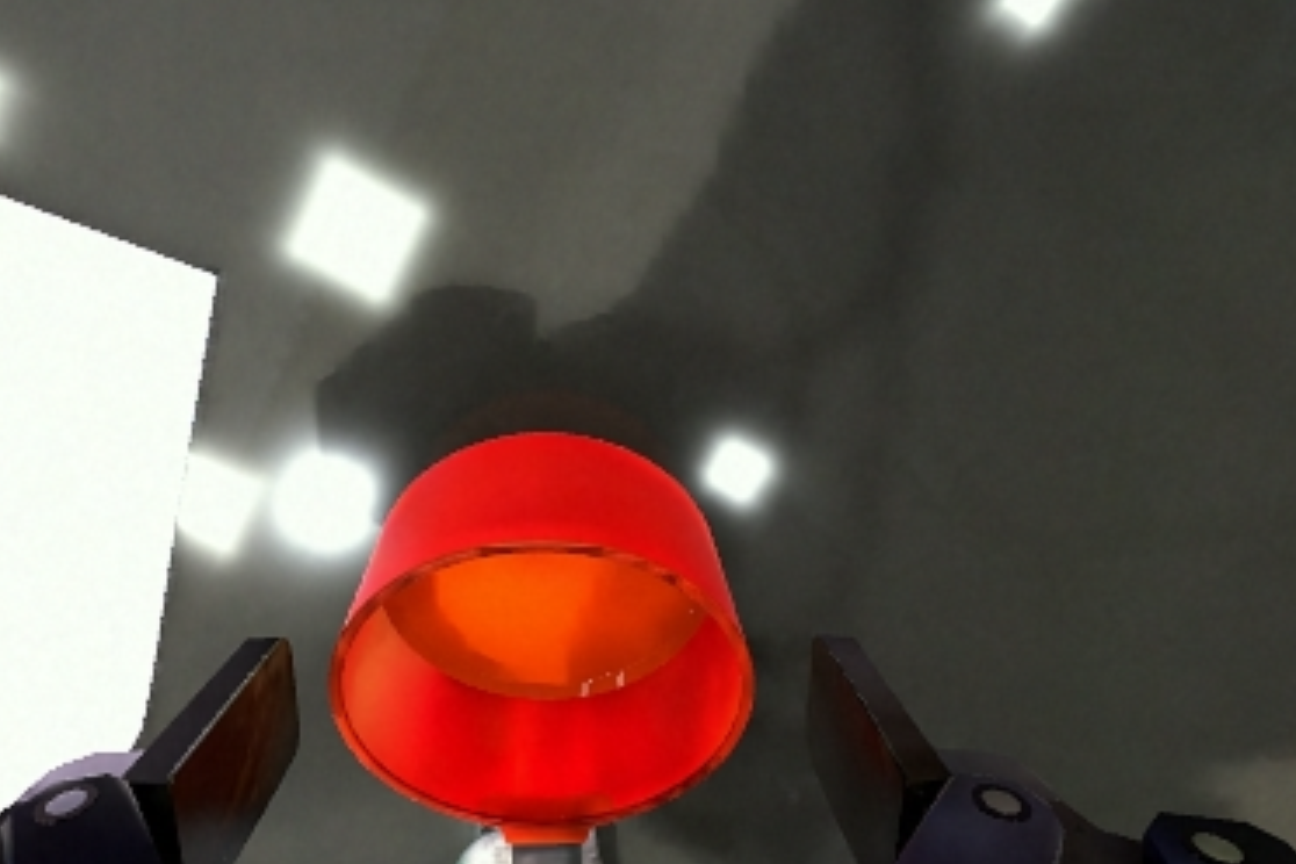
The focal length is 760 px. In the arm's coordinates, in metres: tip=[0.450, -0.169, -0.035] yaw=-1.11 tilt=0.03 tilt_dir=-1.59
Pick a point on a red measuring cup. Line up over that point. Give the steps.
Red measuring cup: at (513, 667)
Going straight down, the gripper lands at: (556, 606)
Gap right in the picture ≈ -0.010 m
Gap up in the picture ≈ -0.017 m
Picture right, in the arm's axes = (cos(yaw), sin(yaw)) = (cos(-1.11), sin(-1.11)) = (0.445, -0.896)
Picture up, in the arm's axes = (-sin(yaw), cos(yaw)) = (0.896, 0.445)
Move = gap right * picture right + gap up * picture up = -0.010 * (0.445, -0.896) + (-0.017) * (0.896, 0.445) = (-0.020, 0.001) m
Target = tip + move = (0.450, -0.169) + (-0.020, 0.001) = (0.430, -0.168) m
Distance to move = sqrt((-0.020)^2 + 0.001^2) = 0.02002 m
Lined up before moving (within 0.02 m)? 0.02002 >= 0.02, so no
